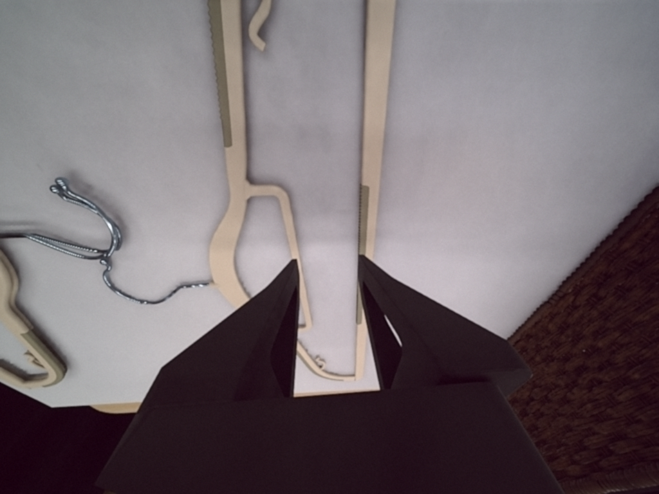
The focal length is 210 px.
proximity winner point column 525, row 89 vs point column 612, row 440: point column 525, row 89
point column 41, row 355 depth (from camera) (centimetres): 20.3
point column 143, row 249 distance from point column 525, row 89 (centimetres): 25.5
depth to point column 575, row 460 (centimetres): 19.8
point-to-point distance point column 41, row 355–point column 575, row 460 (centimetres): 51.5
